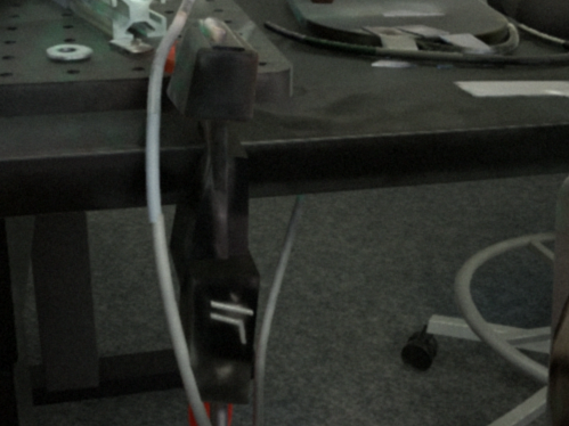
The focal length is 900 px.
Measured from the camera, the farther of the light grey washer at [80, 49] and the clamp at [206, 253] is the light grey washer.
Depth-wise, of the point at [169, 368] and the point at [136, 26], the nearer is the point at [136, 26].
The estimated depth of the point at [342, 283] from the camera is one hundred eighty-six centimetres.
